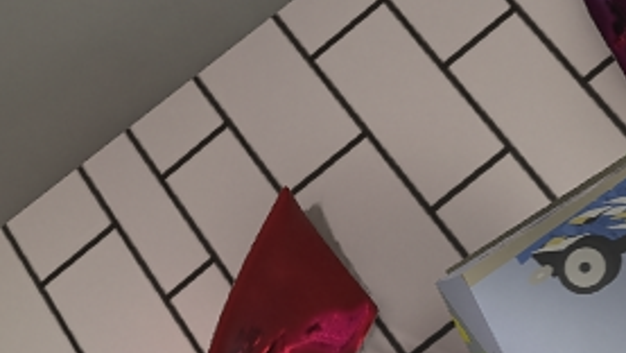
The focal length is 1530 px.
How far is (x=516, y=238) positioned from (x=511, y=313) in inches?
1.74

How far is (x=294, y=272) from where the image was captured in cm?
104.6

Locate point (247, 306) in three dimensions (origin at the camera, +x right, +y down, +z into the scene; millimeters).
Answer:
(-43, 86, 1019)

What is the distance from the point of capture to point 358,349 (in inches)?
43.76

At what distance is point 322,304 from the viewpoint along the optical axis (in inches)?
42.31

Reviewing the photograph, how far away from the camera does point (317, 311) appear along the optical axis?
107.5 cm

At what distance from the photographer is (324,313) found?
1078 millimetres

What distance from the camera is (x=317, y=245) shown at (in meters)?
1.054

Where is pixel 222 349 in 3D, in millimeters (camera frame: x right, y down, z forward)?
(-59, 113, 1008)

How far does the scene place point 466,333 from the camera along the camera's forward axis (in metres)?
0.938

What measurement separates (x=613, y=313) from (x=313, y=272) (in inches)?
9.66

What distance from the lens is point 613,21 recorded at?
43.12 inches
